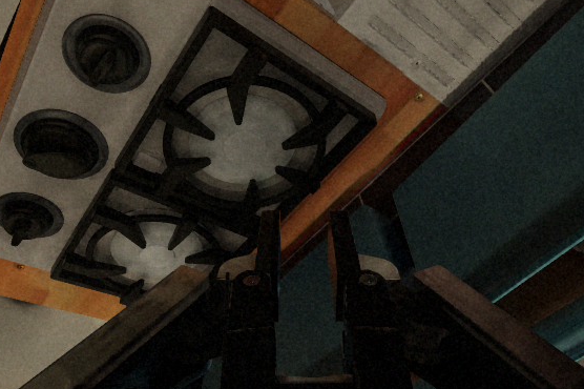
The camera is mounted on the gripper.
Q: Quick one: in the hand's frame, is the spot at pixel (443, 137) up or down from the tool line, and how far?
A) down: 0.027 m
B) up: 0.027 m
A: A
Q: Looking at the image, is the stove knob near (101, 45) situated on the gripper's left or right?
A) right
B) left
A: B
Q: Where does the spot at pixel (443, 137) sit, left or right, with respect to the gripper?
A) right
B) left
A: A
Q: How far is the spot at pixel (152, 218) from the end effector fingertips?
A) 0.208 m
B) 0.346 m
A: A
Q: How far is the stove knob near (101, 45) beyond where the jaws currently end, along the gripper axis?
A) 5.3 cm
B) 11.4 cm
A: B
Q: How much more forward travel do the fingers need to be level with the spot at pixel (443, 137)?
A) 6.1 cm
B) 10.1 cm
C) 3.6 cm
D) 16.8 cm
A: D
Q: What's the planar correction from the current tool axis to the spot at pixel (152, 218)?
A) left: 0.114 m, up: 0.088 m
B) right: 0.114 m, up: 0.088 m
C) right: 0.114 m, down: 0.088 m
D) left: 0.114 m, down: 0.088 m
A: D
